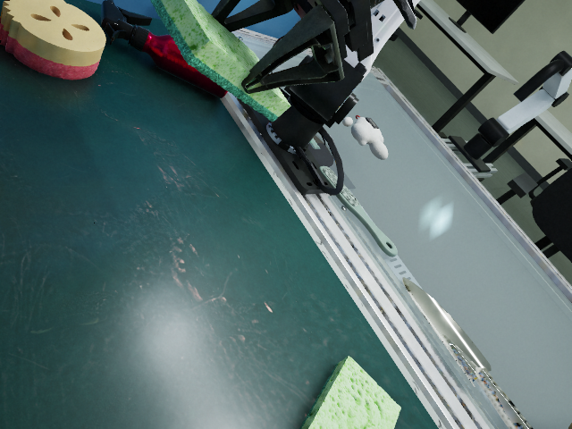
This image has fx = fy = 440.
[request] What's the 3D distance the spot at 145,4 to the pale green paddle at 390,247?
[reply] 551 mm
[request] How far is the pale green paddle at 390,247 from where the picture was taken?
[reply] 627 mm
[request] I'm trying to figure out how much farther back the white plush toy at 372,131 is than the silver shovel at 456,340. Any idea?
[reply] 244 mm
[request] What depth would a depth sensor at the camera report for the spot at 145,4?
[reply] 722 mm
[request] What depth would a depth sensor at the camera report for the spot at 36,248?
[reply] 340 mm
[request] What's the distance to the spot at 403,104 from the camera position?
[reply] 1190 mm
